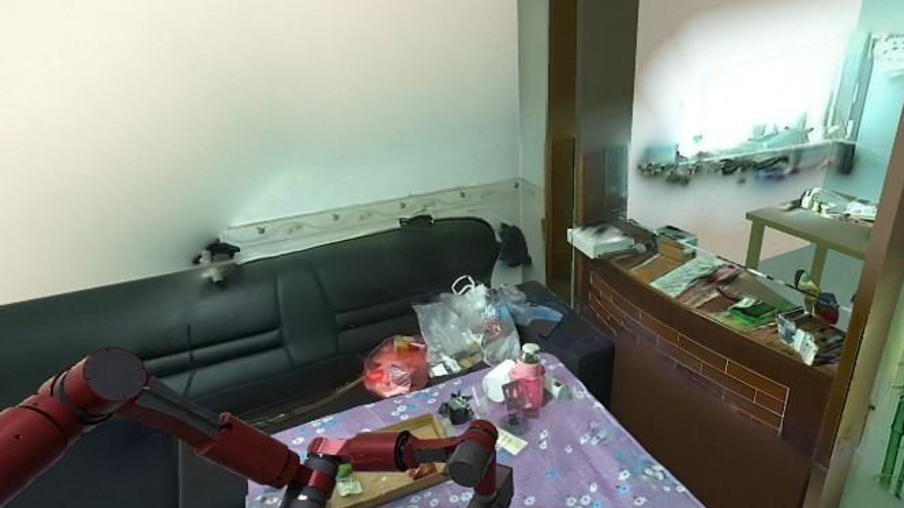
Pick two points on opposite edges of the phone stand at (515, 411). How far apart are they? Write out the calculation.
Actual span ≈ 14.5 cm
Edge pixels: (513, 434), (518, 378)
Span in the image = √((518 − 513)² + (434 − 378)²) = 56 px
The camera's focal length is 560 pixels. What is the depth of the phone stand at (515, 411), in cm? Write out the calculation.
Depth = focal length × actual span ÷ span in the image = 560 × 14.5 ÷ 56 = 145.0 cm
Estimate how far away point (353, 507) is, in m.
1.22
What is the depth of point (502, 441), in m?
1.42
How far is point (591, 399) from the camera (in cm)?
156.2
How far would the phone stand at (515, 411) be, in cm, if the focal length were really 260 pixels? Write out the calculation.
Depth = focal length × actual span ÷ span in the image = 260 × 14.5 ÷ 56 = 67.3 cm
